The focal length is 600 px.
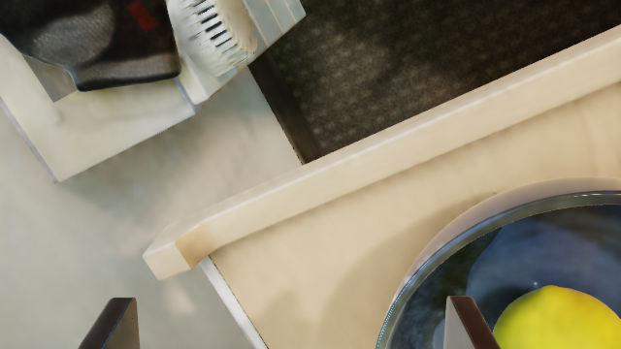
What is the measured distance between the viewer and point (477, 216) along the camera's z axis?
9.51 inches

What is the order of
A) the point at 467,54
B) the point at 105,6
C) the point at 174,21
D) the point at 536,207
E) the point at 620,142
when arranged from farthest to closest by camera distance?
the point at 467,54 > the point at 174,21 > the point at 105,6 > the point at 620,142 > the point at 536,207

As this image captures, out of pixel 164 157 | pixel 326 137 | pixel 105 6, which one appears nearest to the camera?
pixel 105 6

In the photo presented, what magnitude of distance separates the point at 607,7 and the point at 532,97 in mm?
745

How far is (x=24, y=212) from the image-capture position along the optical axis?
40.8 centimetres

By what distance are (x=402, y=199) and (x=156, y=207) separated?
0.308m

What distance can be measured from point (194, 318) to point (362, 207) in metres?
0.282

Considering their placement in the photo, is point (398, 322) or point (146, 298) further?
point (146, 298)

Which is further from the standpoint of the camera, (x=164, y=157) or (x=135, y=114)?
(x=164, y=157)

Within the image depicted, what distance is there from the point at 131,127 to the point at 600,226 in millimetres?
296

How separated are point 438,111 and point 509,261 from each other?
8.2 cm

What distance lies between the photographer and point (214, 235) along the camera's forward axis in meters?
0.326

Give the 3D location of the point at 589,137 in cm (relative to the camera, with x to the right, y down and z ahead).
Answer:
(12.9, -1.7, 27.8)

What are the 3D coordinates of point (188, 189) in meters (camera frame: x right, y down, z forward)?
(-0.124, 0.015, 0.613)

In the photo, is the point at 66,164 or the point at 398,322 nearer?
the point at 398,322

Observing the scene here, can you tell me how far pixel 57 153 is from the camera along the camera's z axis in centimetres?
43.2

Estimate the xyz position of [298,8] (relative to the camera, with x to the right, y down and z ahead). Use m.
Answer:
(-0.016, -0.214, 0.775)

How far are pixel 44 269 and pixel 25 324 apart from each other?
42 millimetres

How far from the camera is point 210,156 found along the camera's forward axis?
2.245 feet

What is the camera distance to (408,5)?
0.941 meters

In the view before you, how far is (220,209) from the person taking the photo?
324 millimetres

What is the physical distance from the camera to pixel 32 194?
420 millimetres

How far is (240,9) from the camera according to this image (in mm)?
424
